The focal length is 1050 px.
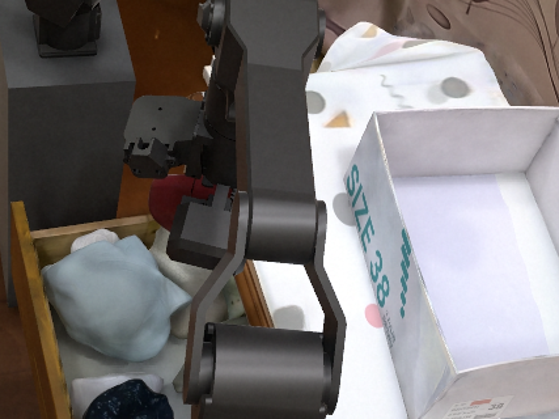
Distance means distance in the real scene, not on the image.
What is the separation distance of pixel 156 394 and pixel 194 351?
0.587 m

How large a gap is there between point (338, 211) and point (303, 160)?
531mm

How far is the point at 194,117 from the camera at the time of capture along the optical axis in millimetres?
815

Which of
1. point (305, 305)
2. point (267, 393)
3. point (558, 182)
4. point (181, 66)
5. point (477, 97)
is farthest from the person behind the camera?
point (181, 66)

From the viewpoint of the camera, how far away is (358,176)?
1.110 metres

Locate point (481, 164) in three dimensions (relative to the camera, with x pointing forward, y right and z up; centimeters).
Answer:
(117.9, 22.6, 5.1)

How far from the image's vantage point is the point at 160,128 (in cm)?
81.4

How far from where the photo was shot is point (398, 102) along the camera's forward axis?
1235 mm

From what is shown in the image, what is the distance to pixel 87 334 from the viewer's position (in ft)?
3.907

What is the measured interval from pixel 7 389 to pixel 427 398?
0.712m

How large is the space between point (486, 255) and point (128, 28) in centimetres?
97.6

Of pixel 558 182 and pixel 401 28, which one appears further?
pixel 401 28

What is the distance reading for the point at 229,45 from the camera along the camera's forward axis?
0.674 m

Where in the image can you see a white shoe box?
(457,237)

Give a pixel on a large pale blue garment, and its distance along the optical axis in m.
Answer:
(121, 314), 1.178 m

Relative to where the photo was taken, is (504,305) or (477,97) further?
(477,97)

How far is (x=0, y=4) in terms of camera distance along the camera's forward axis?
3.950 feet

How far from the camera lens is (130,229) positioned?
1.262 metres

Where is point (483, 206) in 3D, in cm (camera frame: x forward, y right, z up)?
(117.0, 22.7, 0.4)
